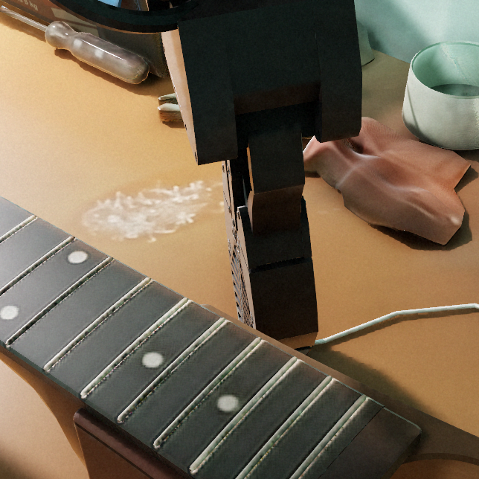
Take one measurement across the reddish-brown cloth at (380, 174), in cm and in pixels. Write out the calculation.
True size ≈ 8.9 cm
Endpoints: (307, 145), (464, 208)
Size in pixels = √((464 − 307)² + (208 − 145)²) = 169 px
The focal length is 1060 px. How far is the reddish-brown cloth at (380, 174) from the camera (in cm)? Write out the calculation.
Depth = focal length × true size ÷ size in pixels = 1060 × 8.9 ÷ 169 = 55.8 cm
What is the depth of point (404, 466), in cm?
33.9
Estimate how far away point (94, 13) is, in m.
0.293
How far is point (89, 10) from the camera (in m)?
0.292
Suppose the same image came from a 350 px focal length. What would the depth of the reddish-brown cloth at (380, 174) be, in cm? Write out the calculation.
Depth = focal length × true size ÷ size in pixels = 350 × 8.9 ÷ 169 = 18.4 cm
